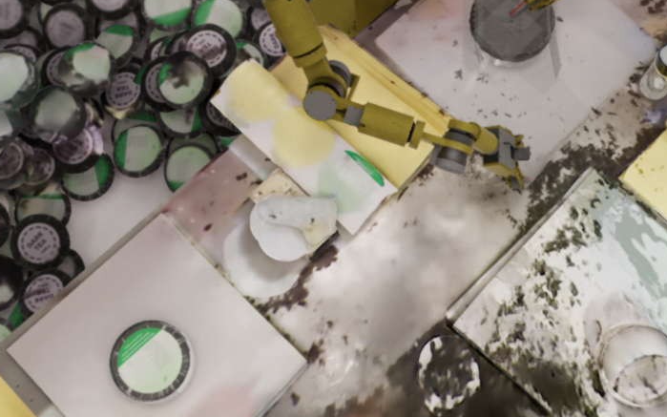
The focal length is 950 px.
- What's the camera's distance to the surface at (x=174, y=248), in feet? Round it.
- The camera is 8 feet from the surface at (x=174, y=248).
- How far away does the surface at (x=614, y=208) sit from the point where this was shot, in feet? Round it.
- The surface at (x=614, y=208) sits about 7 feet away.
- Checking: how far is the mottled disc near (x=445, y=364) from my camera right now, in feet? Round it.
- It's 7 feet away.
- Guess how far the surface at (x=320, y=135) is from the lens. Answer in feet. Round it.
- Looks like 8 feet.
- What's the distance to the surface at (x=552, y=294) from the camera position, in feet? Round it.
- It's about 7 feet away.
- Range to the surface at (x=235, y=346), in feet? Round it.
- About 7 feet.
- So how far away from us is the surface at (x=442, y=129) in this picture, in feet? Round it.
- 8 feet or so.
